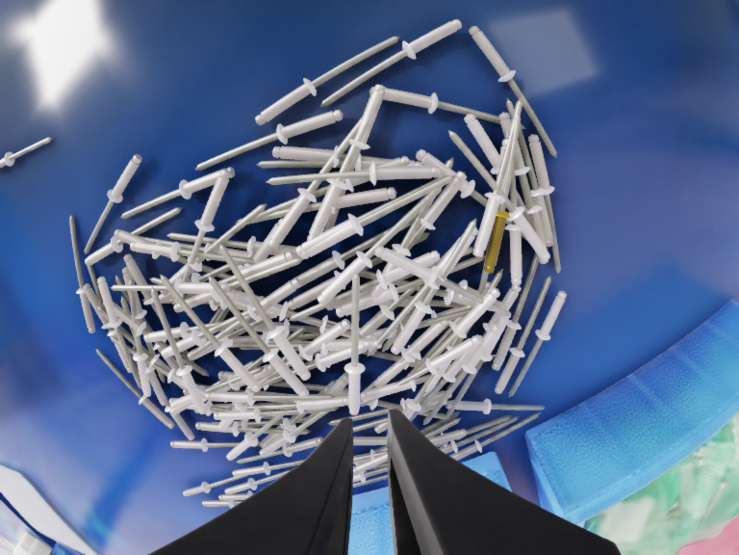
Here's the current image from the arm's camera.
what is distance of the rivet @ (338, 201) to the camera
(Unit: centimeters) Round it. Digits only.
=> 9
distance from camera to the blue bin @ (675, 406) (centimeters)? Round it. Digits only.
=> 10
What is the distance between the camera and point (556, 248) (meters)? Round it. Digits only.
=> 0.10
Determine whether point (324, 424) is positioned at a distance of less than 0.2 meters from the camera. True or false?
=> True
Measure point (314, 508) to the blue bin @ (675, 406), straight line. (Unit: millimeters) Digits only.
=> 141
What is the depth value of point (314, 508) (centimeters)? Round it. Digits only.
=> 4
